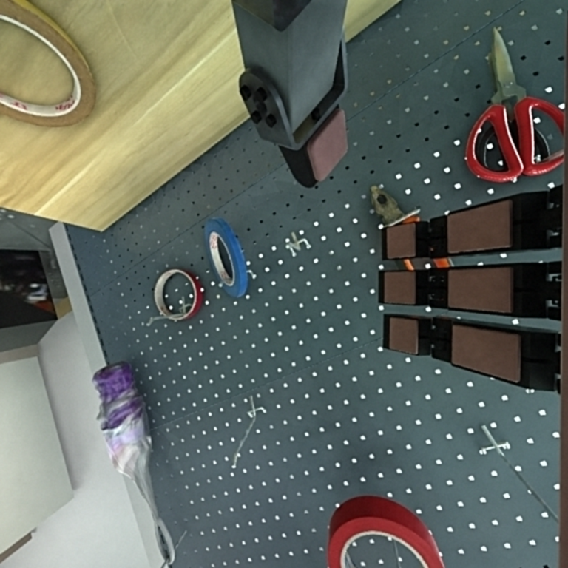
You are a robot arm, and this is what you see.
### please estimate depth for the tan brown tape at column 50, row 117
about 24.2 cm

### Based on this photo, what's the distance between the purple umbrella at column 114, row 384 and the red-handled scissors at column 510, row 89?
about 66.2 cm

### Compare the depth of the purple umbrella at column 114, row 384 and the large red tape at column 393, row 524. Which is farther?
the purple umbrella

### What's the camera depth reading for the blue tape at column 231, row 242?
about 26.6 cm

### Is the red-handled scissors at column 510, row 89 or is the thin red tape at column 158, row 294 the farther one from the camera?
the thin red tape

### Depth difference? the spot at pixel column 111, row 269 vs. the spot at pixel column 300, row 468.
about 12.6 cm

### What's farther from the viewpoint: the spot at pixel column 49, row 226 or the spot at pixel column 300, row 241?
the spot at pixel column 49, row 226

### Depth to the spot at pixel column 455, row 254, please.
about 13.4 cm

